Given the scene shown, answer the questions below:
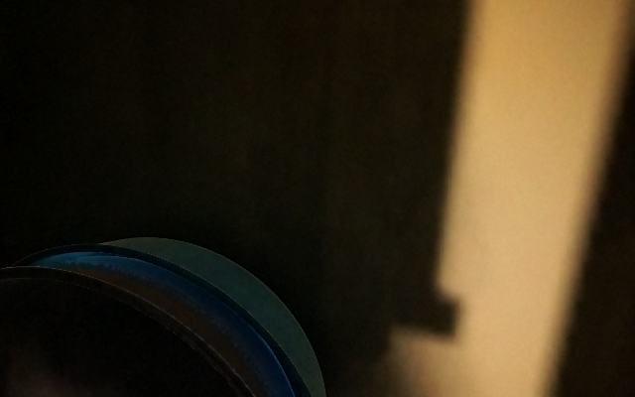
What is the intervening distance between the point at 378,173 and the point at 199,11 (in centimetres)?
6.8

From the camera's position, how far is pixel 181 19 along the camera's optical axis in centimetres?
17.0

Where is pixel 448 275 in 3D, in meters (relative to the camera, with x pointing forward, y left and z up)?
(0.171, -0.038, -0.022)

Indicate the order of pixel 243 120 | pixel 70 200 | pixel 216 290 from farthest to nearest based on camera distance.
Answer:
pixel 70 200 → pixel 243 120 → pixel 216 290

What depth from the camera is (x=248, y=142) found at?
6.91 inches

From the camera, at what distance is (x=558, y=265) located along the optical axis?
0.16 meters

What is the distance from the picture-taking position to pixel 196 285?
152 mm

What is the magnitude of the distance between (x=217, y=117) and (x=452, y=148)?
69mm

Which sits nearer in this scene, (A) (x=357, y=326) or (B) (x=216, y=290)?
(B) (x=216, y=290)

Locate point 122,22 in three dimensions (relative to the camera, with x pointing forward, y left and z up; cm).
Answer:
(17.5, 5.8, 5.2)

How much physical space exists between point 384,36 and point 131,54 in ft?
0.25

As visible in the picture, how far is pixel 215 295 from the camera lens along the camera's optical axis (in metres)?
0.14

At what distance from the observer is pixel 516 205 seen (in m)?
0.16

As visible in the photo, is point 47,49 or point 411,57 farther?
point 47,49

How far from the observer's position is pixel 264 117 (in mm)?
172

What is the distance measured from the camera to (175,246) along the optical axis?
166mm

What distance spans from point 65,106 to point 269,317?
0.319ft

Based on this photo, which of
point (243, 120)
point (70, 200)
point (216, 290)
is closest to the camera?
point (216, 290)

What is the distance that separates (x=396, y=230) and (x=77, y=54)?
11.1 cm

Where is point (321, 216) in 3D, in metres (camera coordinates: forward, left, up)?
(0.176, -0.001, -0.005)

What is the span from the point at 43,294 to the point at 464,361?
5.01 inches

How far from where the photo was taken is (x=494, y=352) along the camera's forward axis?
0.571ft

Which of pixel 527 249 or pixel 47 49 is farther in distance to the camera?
pixel 47 49
